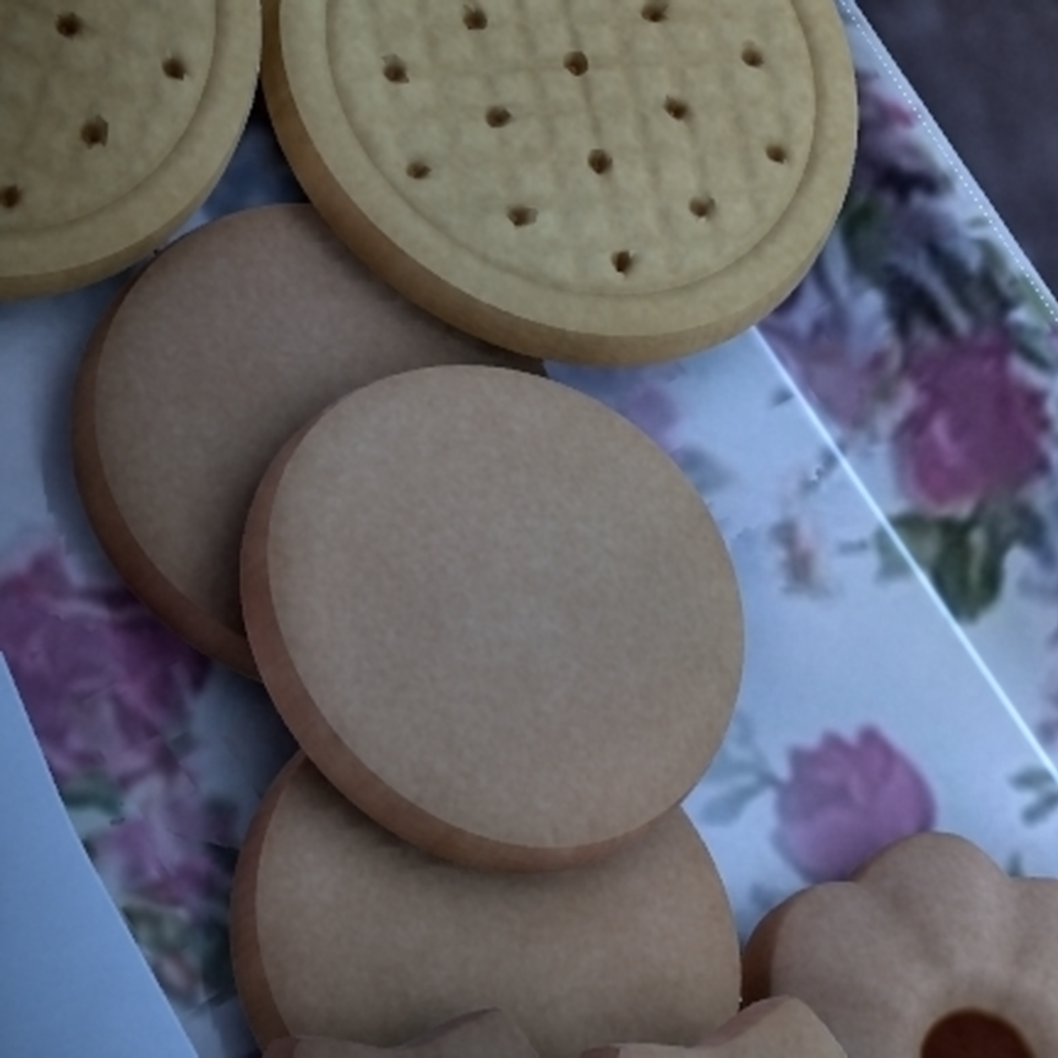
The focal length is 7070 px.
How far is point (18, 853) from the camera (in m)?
0.40
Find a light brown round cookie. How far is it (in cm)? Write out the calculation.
Pixel: (412, 593)
Endpoints: (304, 424), (682, 802)
Size in the image = sqrt((682 - 304)**2 + (802 - 424)**2) = 535 px
True size ~ 4.3 cm
Depth = focal length * true size / size in the image = 7070 * 4.3 / 535 = 56.8 cm
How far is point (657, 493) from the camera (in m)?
0.57
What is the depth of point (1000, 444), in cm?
60.0
